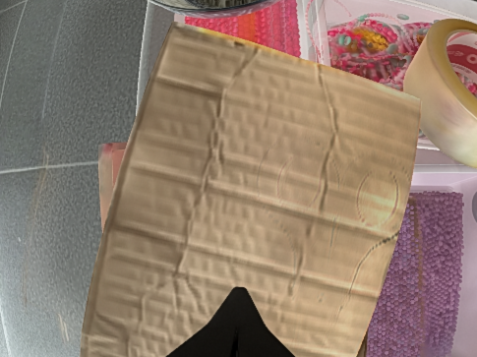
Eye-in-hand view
Operator: which way to nudge the arm for the clear tape roll seen at (467,122), left or right
Robot: right
Operator: Quick one: gripper-relative move to pixel (248,194), all three components in centimetres?
Robot: right by 0.3cm / up by 3.1cm / forward by 2.6cm
Operator: In the image from the wrist camera, what shift lines the gripper up on pixel (246,233) in centimetres?
Robot: right by 0.2cm / up by 1.7cm
Operator: Would the gripper have to move left or right to meet pixel (302,236)?
Robot: right
